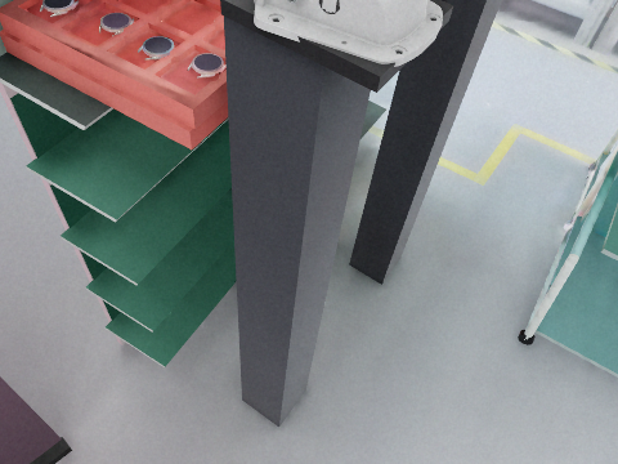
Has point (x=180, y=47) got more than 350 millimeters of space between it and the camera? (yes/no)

Yes

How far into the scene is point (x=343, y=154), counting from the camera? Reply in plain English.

Maybe 794 millimeters.

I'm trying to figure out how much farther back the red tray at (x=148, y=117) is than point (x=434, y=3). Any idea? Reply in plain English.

It's 182 millimeters farther away.

